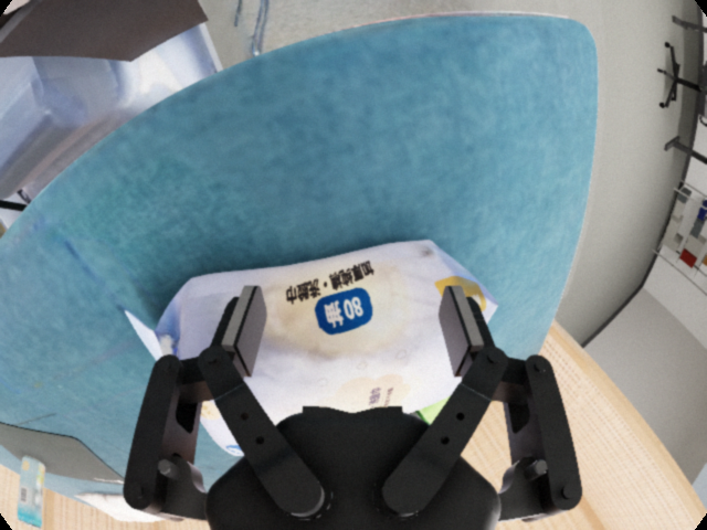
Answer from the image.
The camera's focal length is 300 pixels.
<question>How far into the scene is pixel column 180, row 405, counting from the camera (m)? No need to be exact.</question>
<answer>around 0.10 m</answer>
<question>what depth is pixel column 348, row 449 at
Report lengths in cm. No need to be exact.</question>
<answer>around 7 cm</answer>
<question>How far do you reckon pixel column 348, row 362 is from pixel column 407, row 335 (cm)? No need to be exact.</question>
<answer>around 4 cm</answer>
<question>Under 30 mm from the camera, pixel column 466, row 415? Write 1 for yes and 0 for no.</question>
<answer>0</answer>
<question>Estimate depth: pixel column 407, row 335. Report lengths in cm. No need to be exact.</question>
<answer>around 16 cm</answer>
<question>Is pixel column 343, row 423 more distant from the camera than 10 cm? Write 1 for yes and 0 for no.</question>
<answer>0</answer>
